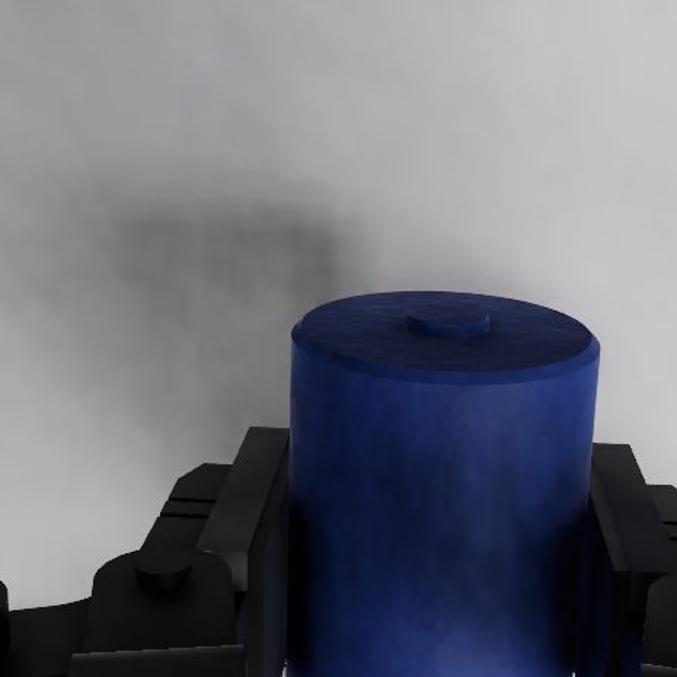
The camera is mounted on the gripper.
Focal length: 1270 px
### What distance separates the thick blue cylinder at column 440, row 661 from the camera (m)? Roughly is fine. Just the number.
0.13

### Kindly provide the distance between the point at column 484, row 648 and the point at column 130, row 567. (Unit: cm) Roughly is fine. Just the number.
4

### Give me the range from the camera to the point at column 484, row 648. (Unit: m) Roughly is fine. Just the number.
0.13

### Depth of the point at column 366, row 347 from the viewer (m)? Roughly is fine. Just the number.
0.13

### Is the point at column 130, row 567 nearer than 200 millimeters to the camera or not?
yes

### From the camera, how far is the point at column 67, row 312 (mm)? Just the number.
179

